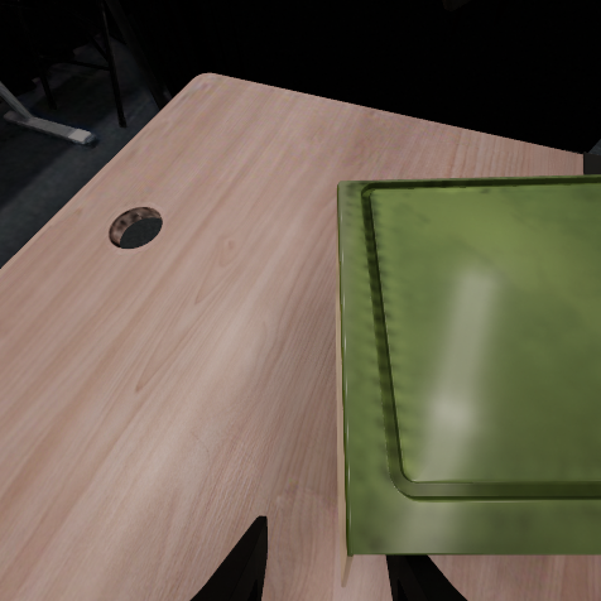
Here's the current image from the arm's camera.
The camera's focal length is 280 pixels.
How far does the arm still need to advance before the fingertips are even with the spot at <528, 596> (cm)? Looking down the gripper's axis, the fingertips are behind the spot at <528, 596> by 5.1 centimeters.
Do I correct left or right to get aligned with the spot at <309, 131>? The spot at <309, 131> lies to the gripper's left.
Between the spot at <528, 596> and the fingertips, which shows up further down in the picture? In the picture, the spot at <528, 596> appears further down.
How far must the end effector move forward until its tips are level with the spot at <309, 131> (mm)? Along where the gripper points, the separation between its tips and the spot at <309, 131> is 259 millimeters.
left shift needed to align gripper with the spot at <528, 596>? No
